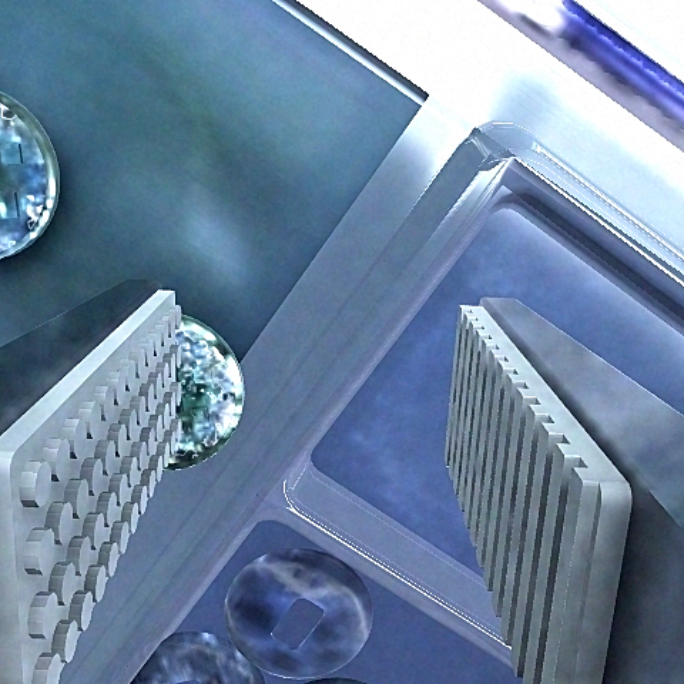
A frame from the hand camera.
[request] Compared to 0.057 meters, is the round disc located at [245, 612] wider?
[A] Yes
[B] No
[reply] B
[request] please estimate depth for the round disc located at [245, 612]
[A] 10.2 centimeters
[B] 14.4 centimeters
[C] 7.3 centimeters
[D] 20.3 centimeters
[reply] B
